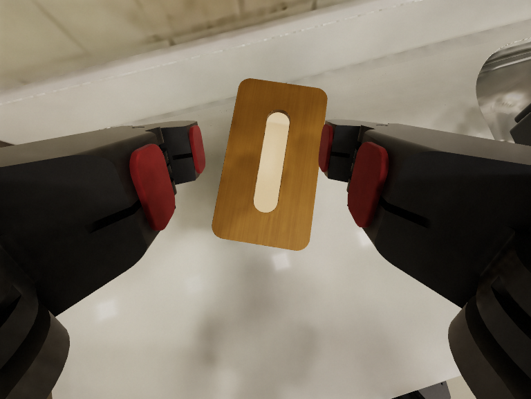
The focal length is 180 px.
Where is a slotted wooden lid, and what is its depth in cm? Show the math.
Position in the image: (299, 99)
Edge pixels: (258, 244), (285, 83)
Apparent size = √((285 − 258)² + (244 − 83)²) = 163 px
Actual size ≈ 22.0 cm
Depth = focal length × actual size / apparent size = 180 × 22.0 / 163 = 24.3 cm
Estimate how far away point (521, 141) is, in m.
0.25
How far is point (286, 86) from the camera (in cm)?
25.1
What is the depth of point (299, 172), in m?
0.24
